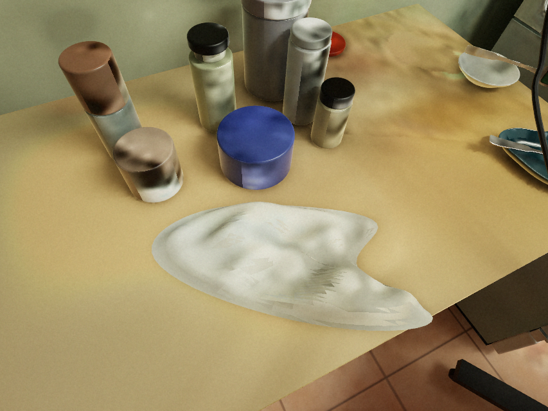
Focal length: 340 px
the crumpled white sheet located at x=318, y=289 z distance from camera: 354mm
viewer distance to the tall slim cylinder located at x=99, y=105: 377mm
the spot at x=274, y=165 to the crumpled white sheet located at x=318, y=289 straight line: 158mm
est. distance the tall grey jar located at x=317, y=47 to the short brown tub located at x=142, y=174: 257mm
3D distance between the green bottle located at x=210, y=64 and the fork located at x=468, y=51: 374mm
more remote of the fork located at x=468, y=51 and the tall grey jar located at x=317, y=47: the fork
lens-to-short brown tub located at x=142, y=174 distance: 383mm
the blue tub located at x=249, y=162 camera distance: 403mm
